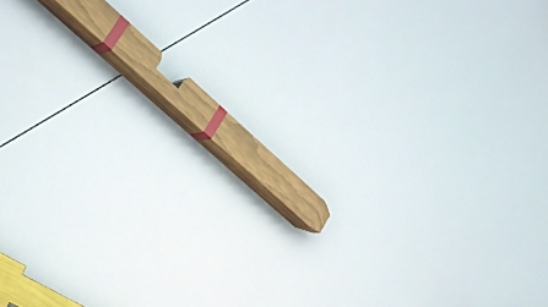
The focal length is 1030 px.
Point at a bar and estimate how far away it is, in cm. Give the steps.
Pixel: (124, 45)
Endpoints: (128, 81), (158, 48)
Size in pixels = √((158 − 128)² + (81 − 48)²) = 45 px
Real size ≈ 1.5 cm
Distance = focal length × real size ÷ size in pixels = 1030 × 1.5 ÷ 45 = 34.3 cm
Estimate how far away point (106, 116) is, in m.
0.347
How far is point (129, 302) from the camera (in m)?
0.353
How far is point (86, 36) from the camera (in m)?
0.336
